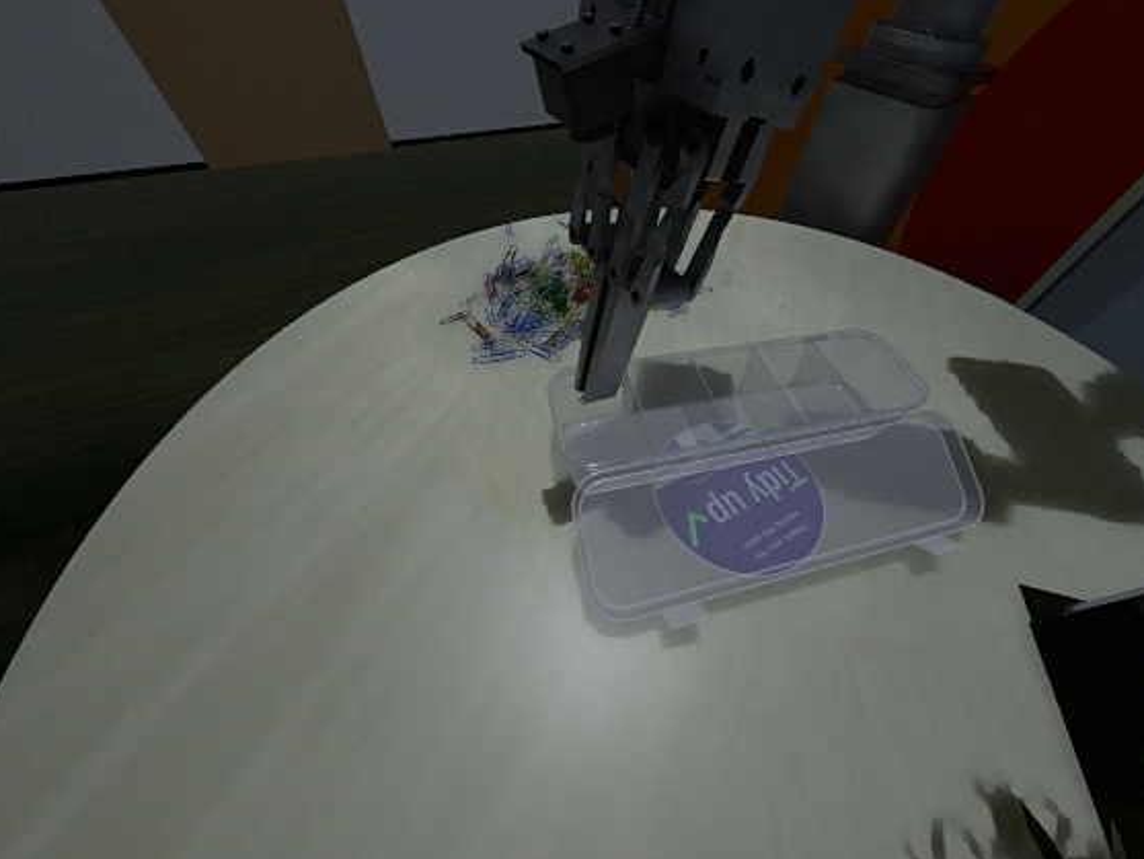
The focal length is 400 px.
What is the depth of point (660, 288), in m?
0.167
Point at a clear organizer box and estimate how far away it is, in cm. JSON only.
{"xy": [666, 488], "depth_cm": 25.8}
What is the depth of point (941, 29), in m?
0.446
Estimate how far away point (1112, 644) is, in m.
0.213
